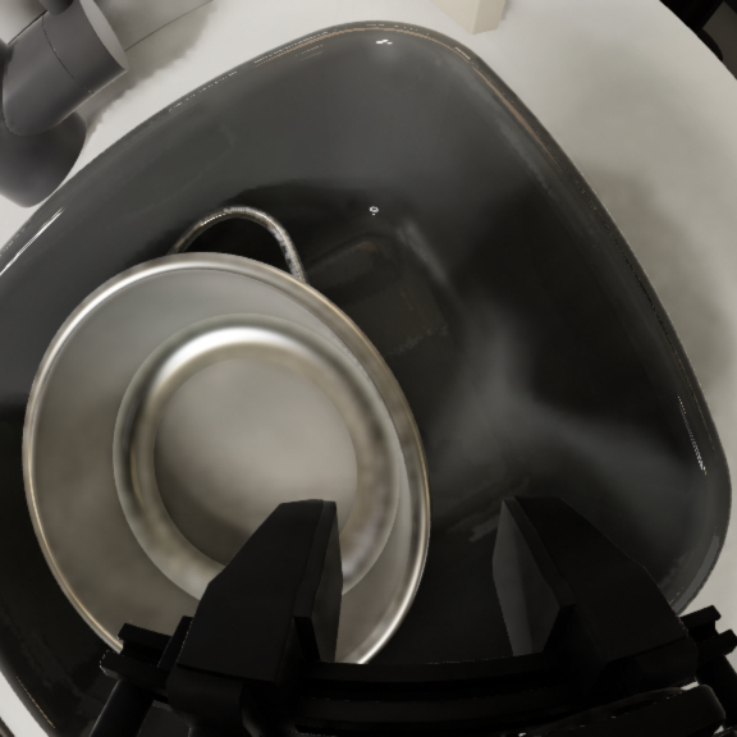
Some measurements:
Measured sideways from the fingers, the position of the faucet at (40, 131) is 3.9in left.
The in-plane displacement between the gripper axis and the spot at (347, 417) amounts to 0.8in left and 0.2in up.
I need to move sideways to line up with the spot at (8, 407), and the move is 6.6in left.
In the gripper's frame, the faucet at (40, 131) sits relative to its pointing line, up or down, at 4.0in up.
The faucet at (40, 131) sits 2.5in from the camera.
